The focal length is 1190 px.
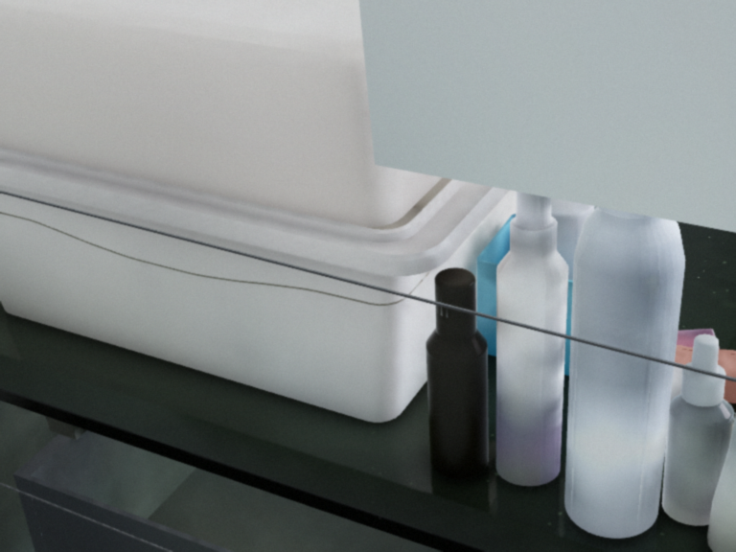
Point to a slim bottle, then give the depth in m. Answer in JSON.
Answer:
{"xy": [521, 441], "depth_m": 0.677}

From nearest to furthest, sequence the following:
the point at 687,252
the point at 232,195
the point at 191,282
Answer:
1. the point at 232,195
2. the point at 191,282
3. the point at 687,252

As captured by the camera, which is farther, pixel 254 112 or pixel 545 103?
pixel 254 112

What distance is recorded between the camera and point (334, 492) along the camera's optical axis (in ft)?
2.304

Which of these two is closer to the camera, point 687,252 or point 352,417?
point 352,417

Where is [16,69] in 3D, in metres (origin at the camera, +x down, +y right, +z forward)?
(-0.127, -0.217, 0.732)

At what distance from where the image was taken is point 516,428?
67.3 centimetres

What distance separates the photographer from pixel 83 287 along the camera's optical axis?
0.819 meters

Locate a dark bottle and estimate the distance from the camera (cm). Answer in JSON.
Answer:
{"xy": [463, 425], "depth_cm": 68.0}

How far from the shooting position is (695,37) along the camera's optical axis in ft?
1.496

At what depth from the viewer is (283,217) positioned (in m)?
0.673

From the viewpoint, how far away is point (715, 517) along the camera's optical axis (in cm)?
63.0

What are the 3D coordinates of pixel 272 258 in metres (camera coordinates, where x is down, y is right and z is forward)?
(-0.010, -0.056, 0.703)

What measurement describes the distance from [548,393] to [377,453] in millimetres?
126

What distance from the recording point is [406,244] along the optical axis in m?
0.645

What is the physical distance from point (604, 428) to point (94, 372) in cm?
37.3

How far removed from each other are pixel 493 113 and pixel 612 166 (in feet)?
0.187

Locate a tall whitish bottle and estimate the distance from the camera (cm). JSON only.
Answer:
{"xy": [623, 423], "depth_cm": 61.0}

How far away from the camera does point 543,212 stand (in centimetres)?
60.7

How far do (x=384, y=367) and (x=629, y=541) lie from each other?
174mm
